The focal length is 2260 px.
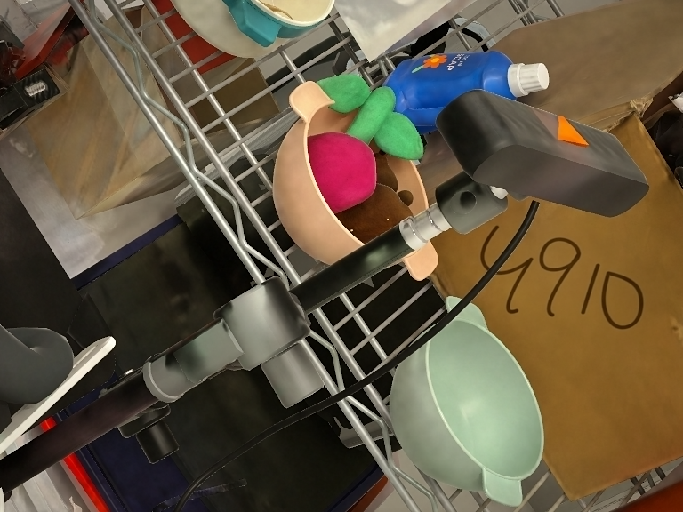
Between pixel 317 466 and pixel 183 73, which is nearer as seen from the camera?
pixel 183 73

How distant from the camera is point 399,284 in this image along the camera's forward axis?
1944 mm

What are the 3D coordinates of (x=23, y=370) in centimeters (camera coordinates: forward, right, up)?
(105.0, -14.8, -5.3)

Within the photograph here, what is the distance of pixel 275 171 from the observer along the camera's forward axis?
1518 mm

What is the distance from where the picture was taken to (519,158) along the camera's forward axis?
107.9cm

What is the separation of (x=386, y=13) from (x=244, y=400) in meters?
0.47

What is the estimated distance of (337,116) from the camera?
5.117 ft

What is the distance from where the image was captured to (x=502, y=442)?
156.0 centimetres

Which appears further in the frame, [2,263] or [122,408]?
[2,263]

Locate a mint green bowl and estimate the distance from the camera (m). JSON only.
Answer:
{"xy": [483, 420], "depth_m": 1.570}

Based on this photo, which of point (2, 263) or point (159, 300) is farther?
point (159, 300)

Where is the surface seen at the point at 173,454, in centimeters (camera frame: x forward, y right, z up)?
(190.3, -14.1, -16.7)

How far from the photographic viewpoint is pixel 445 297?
1612 mm

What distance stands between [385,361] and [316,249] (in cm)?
9.8

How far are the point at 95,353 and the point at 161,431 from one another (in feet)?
0.46

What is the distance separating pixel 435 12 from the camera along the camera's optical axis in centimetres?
164.3

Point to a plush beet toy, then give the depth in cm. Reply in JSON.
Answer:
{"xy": [349, 160], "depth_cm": 151.7}

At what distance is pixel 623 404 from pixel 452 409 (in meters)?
0.12

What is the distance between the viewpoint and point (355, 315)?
5.090 feet
